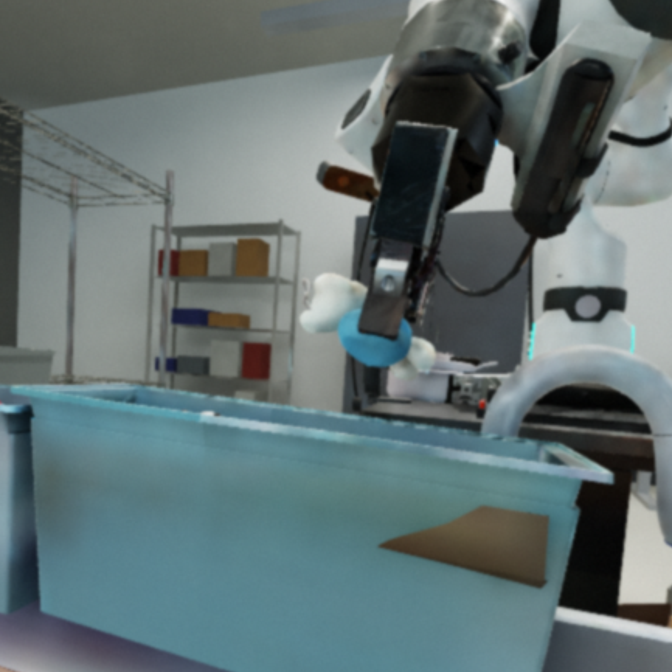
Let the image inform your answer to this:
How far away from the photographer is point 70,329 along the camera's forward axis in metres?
1.95

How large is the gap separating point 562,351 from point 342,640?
0.603ft

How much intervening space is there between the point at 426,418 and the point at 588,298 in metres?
0.39

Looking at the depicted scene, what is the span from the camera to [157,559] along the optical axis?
23.7 cm

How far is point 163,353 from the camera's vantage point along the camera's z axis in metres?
1.86

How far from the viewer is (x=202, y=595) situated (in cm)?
23.2

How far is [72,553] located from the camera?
0.25m

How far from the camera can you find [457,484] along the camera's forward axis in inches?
8.10

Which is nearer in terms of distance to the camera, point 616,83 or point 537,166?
point 616,83

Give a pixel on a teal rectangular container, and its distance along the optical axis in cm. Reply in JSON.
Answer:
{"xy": [272, 498], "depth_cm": 22.3}

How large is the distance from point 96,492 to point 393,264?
19.0cm

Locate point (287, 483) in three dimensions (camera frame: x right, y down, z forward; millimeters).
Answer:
(-21, 63, 221)

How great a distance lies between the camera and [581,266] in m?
0.91

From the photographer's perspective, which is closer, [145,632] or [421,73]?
[145,632]

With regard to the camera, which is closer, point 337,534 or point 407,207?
point 337,534

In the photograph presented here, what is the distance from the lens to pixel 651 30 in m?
0.36

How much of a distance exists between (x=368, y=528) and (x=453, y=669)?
0.209 feet

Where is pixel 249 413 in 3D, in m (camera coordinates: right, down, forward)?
(-0.054, 0.048, 0.318)
